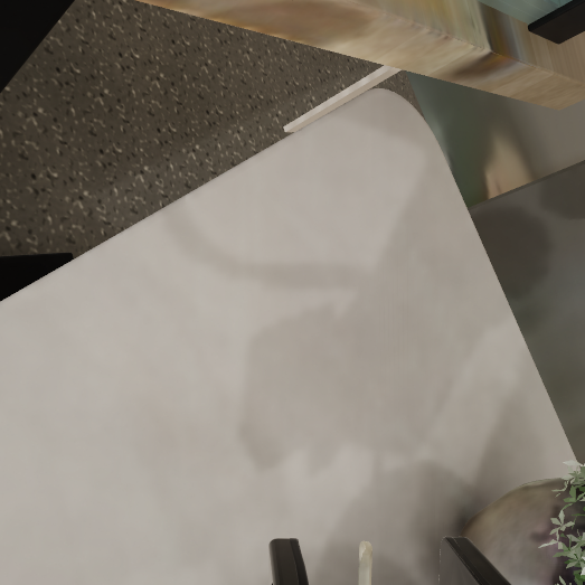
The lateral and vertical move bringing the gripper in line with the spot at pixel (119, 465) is 6.5 cm to the left and 2.5 cm up.
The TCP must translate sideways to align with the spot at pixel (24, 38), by 13.1 cm to the left.
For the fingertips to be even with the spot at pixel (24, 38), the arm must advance 15.5 cm.
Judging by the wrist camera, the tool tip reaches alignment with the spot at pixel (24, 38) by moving up.
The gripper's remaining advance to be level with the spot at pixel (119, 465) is 1.2 cm.
